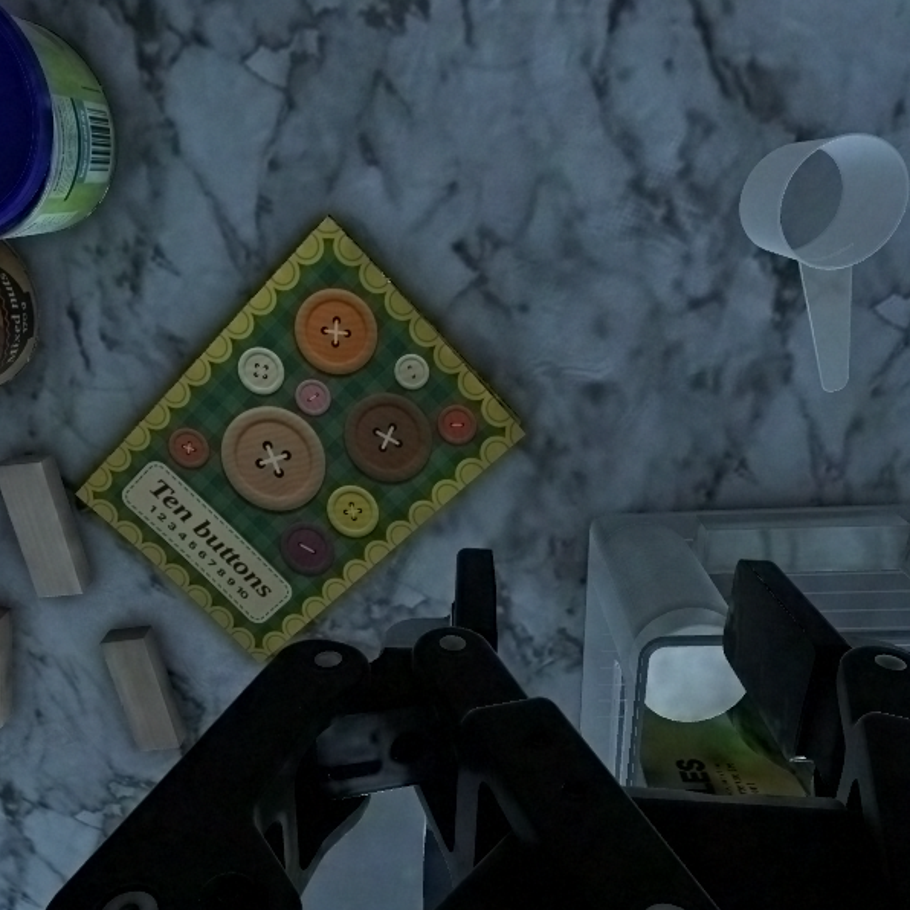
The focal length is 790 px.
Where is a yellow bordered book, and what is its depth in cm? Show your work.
Pixel: (242, 484)
Opposite edges: (201, 353), (395, 547)
Size in the image = sqrt((395 - 201)^2 + (547 - 353)^2) = 274 px
Real size ≈ 13.1 cm
Distance = focal length * real size / size in the image = 790 * 13.1 / 274 = 37.8 cm
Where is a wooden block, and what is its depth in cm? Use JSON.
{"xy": [147, 690], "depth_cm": 44.7}
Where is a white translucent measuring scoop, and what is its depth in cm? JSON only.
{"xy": [813, 199], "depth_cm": 34.1}
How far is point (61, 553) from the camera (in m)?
0.414
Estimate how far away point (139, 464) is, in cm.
39.7
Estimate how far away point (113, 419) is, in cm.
39.8
